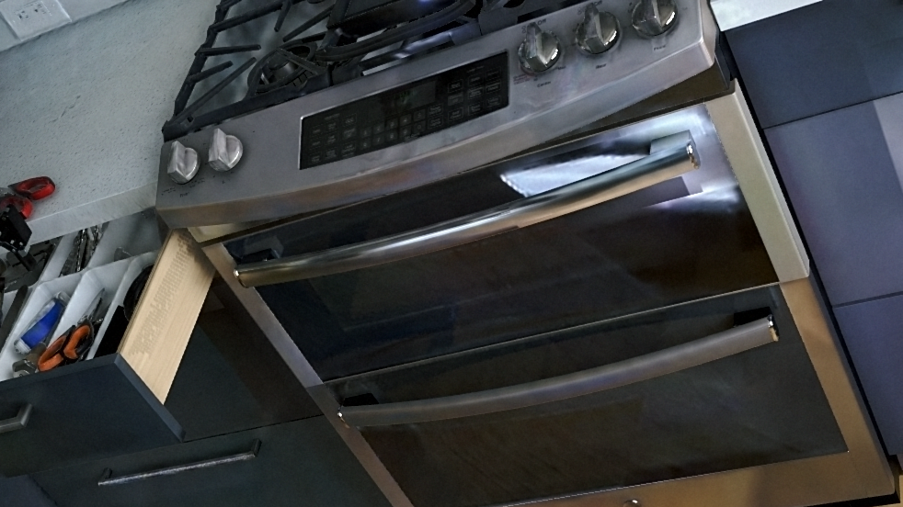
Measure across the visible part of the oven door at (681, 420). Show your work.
True size ~ 75.5 cm
Edges: (382, 492), (854, 379)
Size in pixels = sqrt((854 - 382)**2 + (492 - 379)**2) = 485 px
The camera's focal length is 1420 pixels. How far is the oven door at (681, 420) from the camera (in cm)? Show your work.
Distance = focal length * true size / size in pixels = 1420 * 75.5 / 485 = 221.1 cm
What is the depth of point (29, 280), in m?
2.32
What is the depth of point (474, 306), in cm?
196.6
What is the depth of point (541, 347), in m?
2.00
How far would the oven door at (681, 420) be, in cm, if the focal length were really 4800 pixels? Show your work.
Distance = focal length * true size / size in pixels = 4800 * 75.5 / 485 = 747.2 cm
